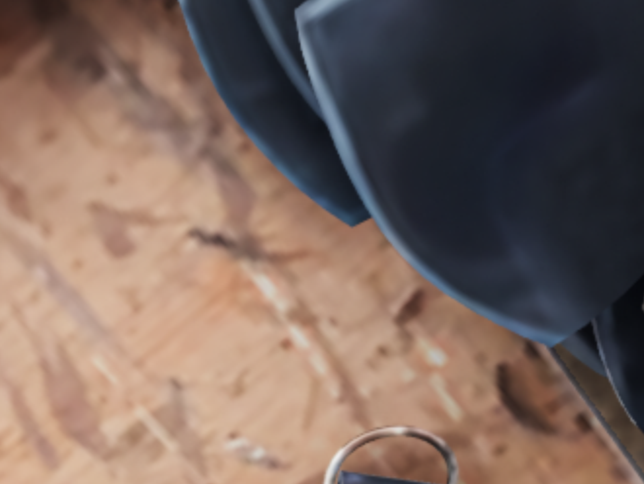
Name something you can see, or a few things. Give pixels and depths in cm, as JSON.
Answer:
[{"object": "leather blank", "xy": [566, 129], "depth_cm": 10.6}]

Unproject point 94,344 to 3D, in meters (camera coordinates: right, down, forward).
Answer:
(-0.041, 0.019, 0.158)

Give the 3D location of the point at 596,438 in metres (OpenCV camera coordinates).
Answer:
(0.049, 0.035, 0.158)

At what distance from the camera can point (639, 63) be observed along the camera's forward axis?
0.104 metres

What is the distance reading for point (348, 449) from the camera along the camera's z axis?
5.99 inches

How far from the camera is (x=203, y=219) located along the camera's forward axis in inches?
6.02

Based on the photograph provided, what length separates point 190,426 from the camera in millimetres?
161

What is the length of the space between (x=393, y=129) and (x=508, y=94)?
0.044 ft

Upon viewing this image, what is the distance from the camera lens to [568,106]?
105 millimetres

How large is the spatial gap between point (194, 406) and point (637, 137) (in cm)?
9.0

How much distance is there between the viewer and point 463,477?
0.160 meters

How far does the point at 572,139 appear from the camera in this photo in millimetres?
107

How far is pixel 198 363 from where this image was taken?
15.8cm
